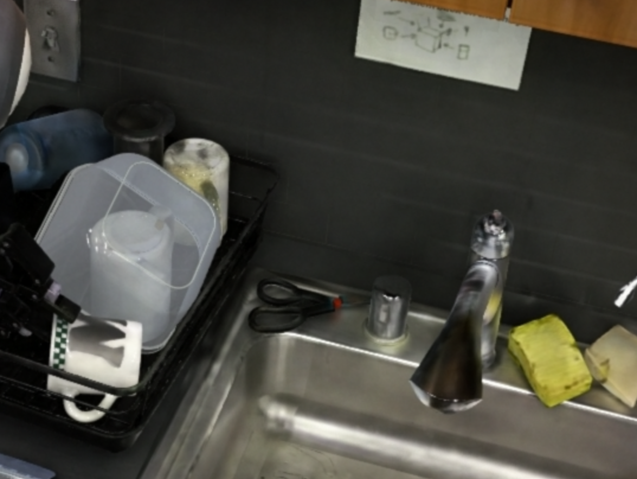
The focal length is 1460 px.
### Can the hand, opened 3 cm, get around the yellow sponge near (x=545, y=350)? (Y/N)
N.

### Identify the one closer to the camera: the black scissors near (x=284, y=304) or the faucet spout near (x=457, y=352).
The faucet spout is closer to the camera.

